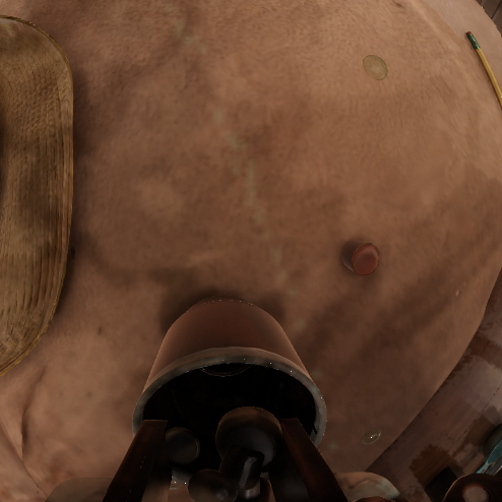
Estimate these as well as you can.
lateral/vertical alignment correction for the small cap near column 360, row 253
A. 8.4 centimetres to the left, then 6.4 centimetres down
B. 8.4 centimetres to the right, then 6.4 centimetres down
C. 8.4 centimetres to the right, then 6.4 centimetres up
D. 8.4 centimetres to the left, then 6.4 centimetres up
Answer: C
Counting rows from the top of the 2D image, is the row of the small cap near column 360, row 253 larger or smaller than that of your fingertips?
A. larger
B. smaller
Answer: B
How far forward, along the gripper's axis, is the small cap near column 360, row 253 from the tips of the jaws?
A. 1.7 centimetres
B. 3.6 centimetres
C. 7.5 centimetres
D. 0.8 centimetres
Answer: C
